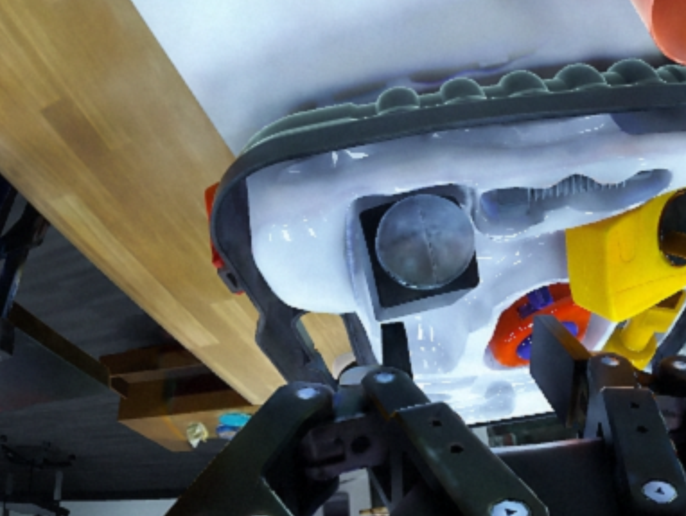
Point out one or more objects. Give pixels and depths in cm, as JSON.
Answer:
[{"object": "silver-topped black container", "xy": [435, 243], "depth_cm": 16.1}]

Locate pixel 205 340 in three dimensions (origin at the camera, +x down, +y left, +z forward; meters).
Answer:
(0.089, 0.152, 0.567)

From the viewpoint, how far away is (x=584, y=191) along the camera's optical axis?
0.553ft

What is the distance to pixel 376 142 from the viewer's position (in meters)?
0.157

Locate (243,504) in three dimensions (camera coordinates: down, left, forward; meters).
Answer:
(0.041, 0.017, 0.081)

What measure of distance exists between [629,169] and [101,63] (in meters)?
0.283

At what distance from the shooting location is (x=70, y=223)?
395 mm

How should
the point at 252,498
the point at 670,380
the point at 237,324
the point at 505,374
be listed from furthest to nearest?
1. the point at 237,324
2. the point at 505,374
3. the point at 670,380
4. the point at 252,498

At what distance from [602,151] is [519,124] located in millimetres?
26

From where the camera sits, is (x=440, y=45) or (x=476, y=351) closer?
(x=440, y=45)

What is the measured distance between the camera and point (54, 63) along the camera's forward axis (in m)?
0.277

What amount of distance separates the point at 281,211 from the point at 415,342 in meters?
0.153

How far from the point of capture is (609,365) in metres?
0.118

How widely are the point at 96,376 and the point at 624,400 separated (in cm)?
47.7

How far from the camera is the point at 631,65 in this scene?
15.2 cm

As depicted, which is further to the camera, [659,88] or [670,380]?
[659,88]

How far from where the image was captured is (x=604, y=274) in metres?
0.170

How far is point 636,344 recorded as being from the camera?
9.78 inches
